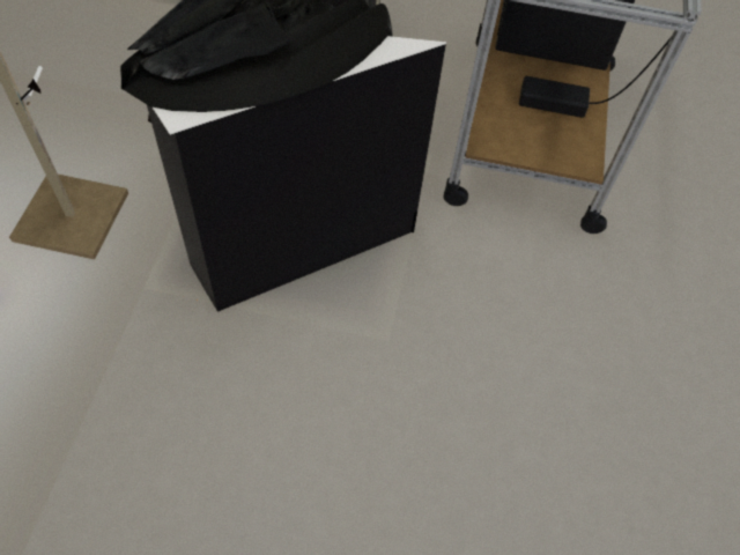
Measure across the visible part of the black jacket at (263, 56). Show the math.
Actual span ≈ 35.0 cm
Endpoints: (130, 56), (367, 56)
Span in the image = 367 − 130 = 237 px
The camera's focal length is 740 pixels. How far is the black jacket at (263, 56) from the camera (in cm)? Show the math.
Depth = focal length × actual span ÷ span in the image = 740 × 35.0 ÷ 237 = 109.3 cm
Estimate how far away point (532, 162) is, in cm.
148.8
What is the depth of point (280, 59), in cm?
109.1
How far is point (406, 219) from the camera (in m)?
1.538
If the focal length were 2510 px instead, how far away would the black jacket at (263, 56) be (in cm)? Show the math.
Depth = focal length × actual span ÷ span in the image = 2510 × 35.0 ÷ 237 = 370.7 cm
